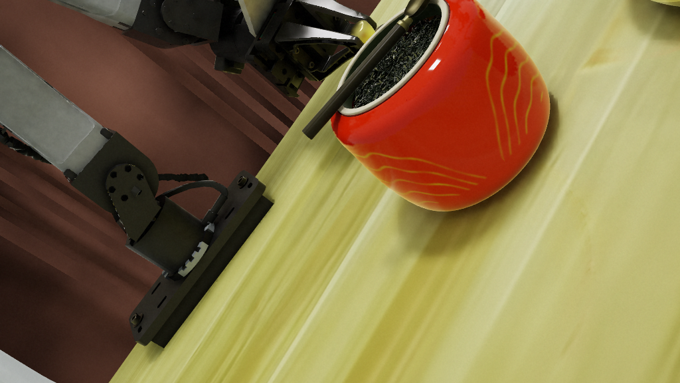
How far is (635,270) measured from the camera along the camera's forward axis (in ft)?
1.04

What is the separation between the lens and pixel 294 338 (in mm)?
502

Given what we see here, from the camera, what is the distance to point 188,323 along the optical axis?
0.66 metres

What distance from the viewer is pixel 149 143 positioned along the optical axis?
5.520 feet

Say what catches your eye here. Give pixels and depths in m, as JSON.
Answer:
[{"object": "red tea caddy", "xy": [450, 95], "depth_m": 0.381}, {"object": "black tea scoop", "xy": [312, 126], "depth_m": 0.428}]

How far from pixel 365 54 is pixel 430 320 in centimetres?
18.8

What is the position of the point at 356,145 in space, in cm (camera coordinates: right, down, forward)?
(1.0, -2.8, 41.6)

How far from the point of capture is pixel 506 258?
1.268ft

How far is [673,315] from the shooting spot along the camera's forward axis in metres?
0.29

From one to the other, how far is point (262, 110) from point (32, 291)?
0.75 meters

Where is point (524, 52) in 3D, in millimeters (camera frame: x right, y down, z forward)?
(116, -87, 422)

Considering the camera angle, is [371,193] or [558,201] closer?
[558,201]

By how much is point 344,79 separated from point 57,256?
56.47 inches

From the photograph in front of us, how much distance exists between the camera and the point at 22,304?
168.8 centimetres

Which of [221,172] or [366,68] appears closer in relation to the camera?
[366,68]

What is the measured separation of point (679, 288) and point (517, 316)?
0.08 meters

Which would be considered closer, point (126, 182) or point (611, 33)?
point (611, 33)

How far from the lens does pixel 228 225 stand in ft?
2.18
